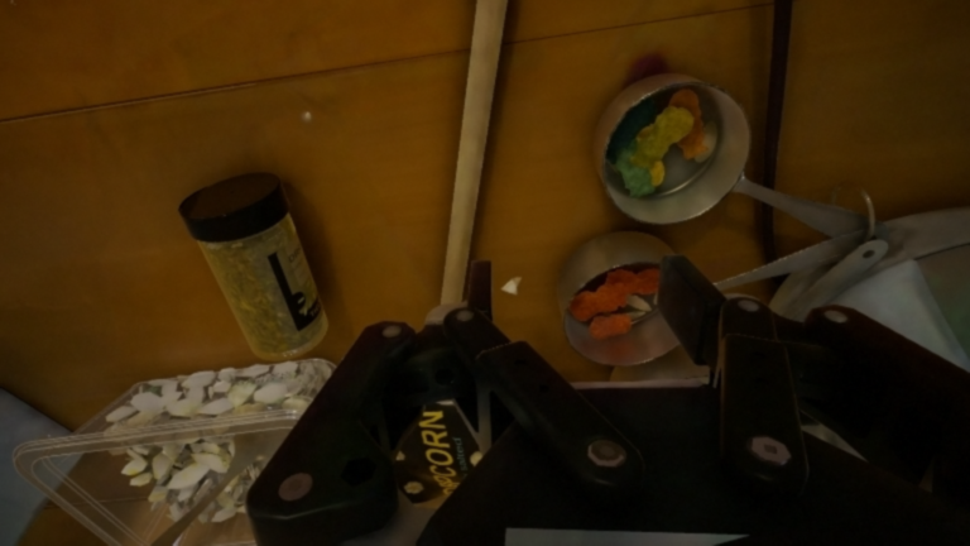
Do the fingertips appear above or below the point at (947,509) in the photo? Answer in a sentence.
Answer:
The fingertips appear above the point at (947,509) in the photo.
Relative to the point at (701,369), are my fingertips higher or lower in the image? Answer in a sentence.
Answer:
In the image, the fingertips appear higher than the point at (701,369).
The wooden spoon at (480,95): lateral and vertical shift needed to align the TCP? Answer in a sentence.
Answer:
The move is 0.033 metres left and 0.057 metres up.
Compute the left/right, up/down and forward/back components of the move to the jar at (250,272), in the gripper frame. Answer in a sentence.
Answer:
Measured from the fingertips in gripper coordinates, the jar at (250,272) lies 0.139 metres left, 0.018 metres down and 0.041 metres forward.
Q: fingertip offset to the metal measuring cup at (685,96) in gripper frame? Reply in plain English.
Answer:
0.057 metres right, 0.056 metres up and 0.066 metres forward in the hand's frame.
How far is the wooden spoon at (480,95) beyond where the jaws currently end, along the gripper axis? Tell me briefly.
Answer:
Around 0.057 metres forward.
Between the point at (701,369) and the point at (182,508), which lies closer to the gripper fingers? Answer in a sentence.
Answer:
That's the point at (701,369).
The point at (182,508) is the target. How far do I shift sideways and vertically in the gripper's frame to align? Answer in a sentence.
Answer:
The alignment correction needed for the point at (182,508) in the end effector's frame is 0.246 metres left and 0.221 metres down.
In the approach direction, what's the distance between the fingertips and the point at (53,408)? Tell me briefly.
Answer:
0.105 metres from the fingertips.
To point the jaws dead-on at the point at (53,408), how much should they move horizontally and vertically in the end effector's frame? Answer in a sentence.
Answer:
Go 0.333 metres left and 0.153 metres down.
